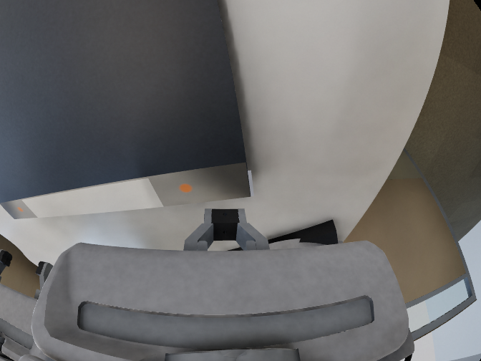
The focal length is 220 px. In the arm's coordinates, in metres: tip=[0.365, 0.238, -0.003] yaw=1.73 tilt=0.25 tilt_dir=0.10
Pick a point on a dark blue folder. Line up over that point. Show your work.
Dark blue folder: pixel (118, 104)
Spot straight below the gripper: (223, 189)
Offset right in the image ~ -0.071 m
Offset up in the image ~ 0.077 m
Image right, in the arm's axes = (cos(yaw), sin(yaw)) = (cos(1.73), sin(1.73)) = (-0.159, 0.987)
Image up, in the arm's axes = (-sin(yaw), cos(yaw)) = (-0.987, -0.159)
Move = offset right * image right + offset up * image up = -0.071 * (-0.159, 0.987) + 0.077 * (-0.987, -0.159) = (-0.065, -0.082) m
Goal = tip + move = (0.365, 0.238) + (-0.065, -0.082) = (0.300, 0.156) m
Distance to move = sqrt((-0.065)**2 + (-0.082)**2) = 0.105 m
Lined up before the move (within 0.02 m)? 0.105 >= 0.02, so no
